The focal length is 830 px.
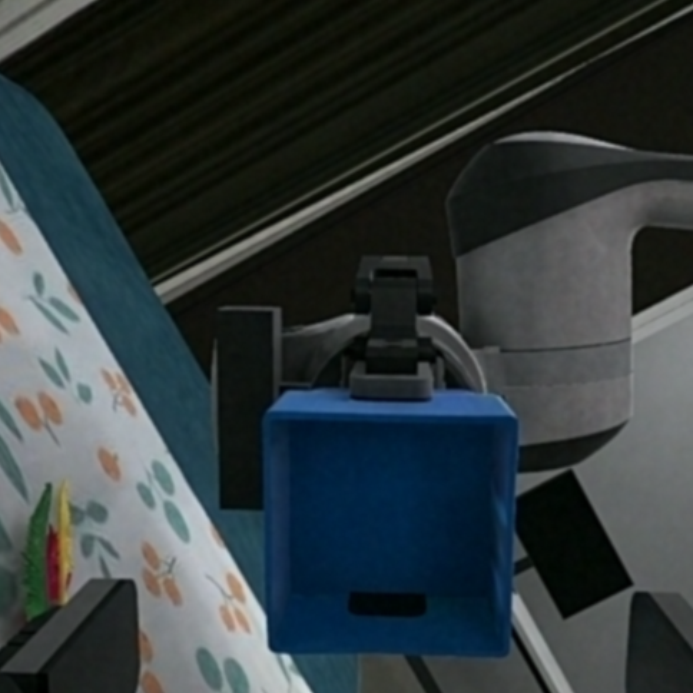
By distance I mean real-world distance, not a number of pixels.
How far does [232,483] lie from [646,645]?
0.262 metres

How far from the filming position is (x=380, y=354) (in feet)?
0.730

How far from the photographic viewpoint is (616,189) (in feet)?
1.405

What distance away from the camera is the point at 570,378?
433mm

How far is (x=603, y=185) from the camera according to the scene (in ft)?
1.398

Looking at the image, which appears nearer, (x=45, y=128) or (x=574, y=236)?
(x=574, y=236)

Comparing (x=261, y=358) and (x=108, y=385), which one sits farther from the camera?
(x=108, y=385)

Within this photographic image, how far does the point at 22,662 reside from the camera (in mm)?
109

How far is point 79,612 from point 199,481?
59.1cm

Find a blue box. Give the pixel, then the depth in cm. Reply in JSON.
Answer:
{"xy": [332, 480], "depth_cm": 23.5}

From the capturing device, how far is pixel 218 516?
0.703 metres

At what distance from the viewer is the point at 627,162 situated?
0.428m

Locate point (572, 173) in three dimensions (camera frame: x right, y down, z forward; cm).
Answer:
(11.3, -8.6, 42.1)

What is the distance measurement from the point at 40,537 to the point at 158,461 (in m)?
0.248

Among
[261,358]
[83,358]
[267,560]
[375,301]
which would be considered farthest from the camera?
[83,358]

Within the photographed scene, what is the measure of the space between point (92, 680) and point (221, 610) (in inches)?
19.75

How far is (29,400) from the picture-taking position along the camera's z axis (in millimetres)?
506

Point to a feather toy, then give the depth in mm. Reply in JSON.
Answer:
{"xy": [42, 567], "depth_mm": 380}

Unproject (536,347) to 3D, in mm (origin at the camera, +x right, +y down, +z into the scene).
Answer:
(99, 1, 434)
